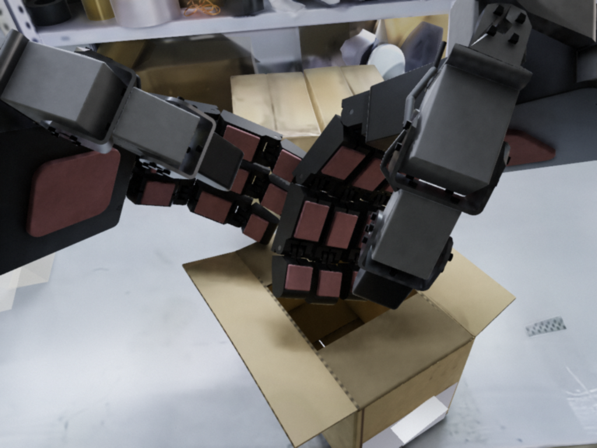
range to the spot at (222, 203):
41.3cm.
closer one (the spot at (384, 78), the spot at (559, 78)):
The spot at (559, 78).
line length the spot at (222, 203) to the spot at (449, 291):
21.4cm.
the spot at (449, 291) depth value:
37.7cm.
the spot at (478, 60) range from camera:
17.9cm.
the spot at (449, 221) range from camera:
19.3cm.
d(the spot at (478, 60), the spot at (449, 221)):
6.6cm.
